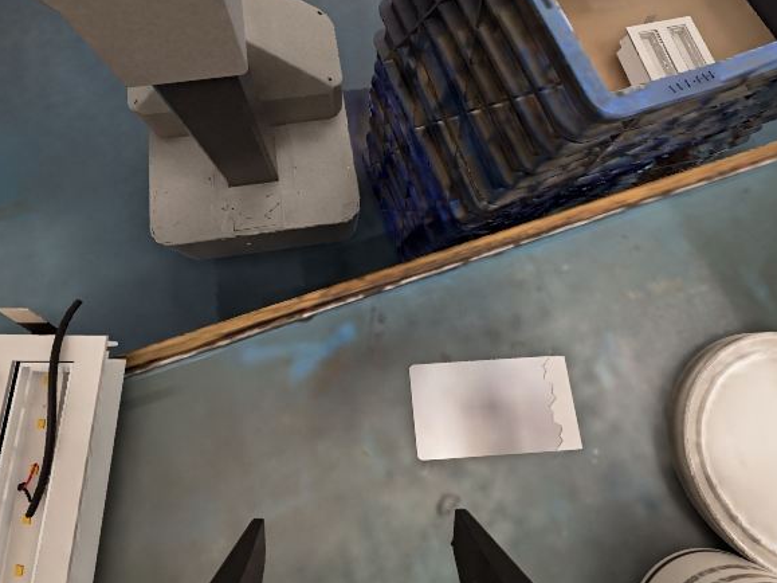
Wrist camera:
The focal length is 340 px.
Operator: How far does the arm still need to advance before the fingertips are even with the white led strip located at x=14, y=572?
Robot: 1.7 inches.
Operator: What is the lateral distance, with direction, from the gripper tips to the white led strip located at x=14, y=572?
Robot: 6.0 inches left.
Operator: The flat rectangular sheet sits on which side of the fingers, left or right?
Robot: Right.
Operator: For a student exercise: find the displacement, in the gripper frame, from the fingertips to the spot at x=104, y=558.
Robot: 5.1 inches left, 3.9 inches down, 2.6 inches forward.
Operator: Which way in the onboard image, up or down, gets the tool pointing at the white led strip located at x=14, y=572?
Robot: Down.
Operator: Compute the depth of the flat rectangular sheet in camera coordinates.
Robot: 7.9 inches.
